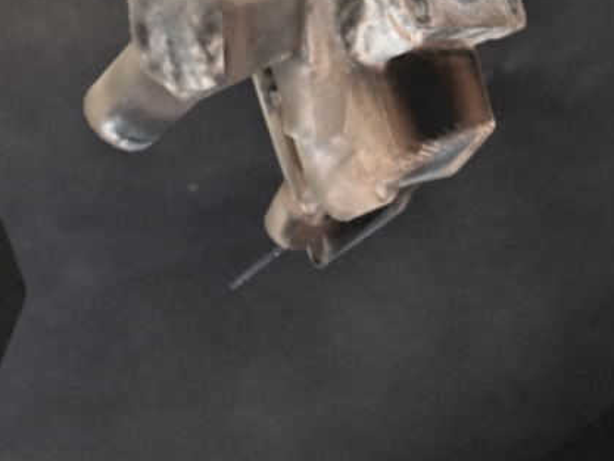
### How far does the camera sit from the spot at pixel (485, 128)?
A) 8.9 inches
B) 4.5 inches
B) 4.5 inches

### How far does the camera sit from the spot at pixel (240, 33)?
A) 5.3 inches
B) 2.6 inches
B) 2.6 inches

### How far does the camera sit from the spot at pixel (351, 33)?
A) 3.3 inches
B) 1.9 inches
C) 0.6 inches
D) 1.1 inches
A) 3.3 inches

